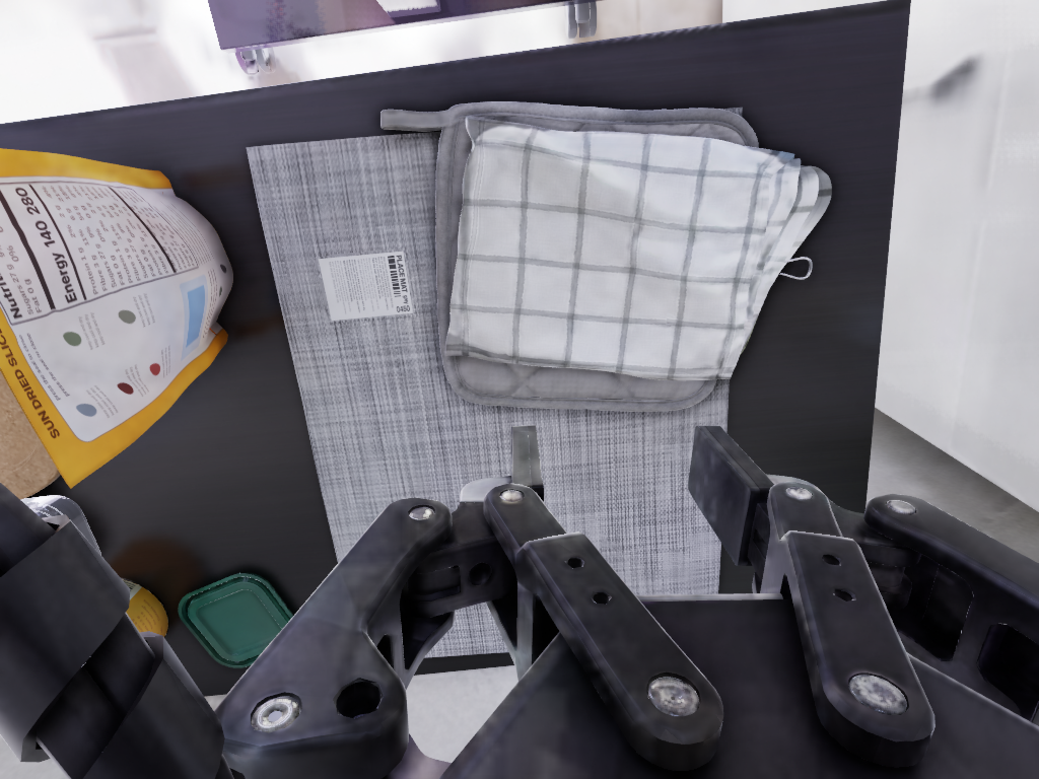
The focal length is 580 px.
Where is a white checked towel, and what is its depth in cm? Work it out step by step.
Position in the image: (569, 218)
Opposite edges: (627, 375), (650, 134)
Apparent size = sqrt((650 - 627)^2 + (375 - 134)^2) = 242 px
True size ≈ 16.3 cm
Depth = focal length * true size / apparent size = 580 * 16.3 / 242 = 39.1 cm
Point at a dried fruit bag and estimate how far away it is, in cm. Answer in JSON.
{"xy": [86, 326], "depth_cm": 28.7}
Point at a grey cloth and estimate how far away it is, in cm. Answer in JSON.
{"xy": [606, 391], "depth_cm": 43.8}
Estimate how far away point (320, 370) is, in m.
0.441
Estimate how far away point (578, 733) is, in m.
0.072
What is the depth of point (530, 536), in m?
0.107
